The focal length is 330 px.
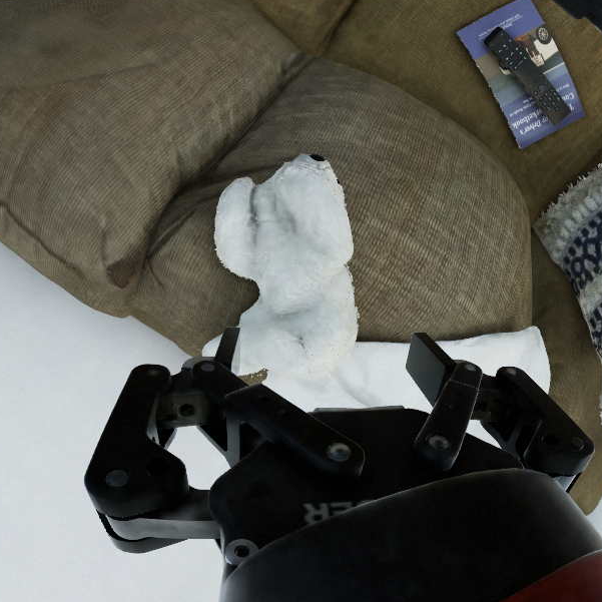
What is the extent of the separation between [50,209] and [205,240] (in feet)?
0.527

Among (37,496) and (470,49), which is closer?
(37,496)

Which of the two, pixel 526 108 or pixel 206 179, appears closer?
pixel 206 179

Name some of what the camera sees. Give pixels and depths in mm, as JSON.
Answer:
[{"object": "black remote control", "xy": [518, 61], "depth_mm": 332}, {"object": "white teddy bear", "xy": [315, 239], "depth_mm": 207}]

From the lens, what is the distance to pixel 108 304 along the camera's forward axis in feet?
1.035

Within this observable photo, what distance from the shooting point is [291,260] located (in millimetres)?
225

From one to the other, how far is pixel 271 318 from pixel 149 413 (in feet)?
0.544

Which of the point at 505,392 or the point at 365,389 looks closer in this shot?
the point at 505,392

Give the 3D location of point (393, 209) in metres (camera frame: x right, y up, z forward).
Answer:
(0.089, 0.085, 0.297)

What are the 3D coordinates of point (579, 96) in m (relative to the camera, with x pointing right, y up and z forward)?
(0.497, 0.333, 0.345)

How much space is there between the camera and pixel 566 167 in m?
0.443

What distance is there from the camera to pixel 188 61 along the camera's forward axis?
0.869ft

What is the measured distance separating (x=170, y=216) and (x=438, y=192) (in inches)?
10.88

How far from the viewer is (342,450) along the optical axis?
0.069m

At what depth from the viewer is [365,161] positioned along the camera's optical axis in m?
0.305

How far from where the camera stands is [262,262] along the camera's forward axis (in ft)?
0.787

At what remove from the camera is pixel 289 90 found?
361 millimetres

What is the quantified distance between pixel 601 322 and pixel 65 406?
2.604ft
